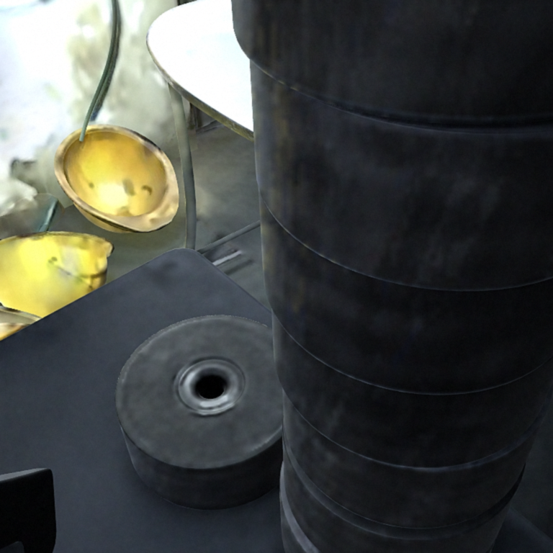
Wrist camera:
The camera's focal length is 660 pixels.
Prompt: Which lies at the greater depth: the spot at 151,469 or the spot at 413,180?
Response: The spot at 151,469.

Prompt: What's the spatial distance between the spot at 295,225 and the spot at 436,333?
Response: About 0.043 meters.

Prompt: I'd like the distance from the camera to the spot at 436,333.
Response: About 0.159 meters.

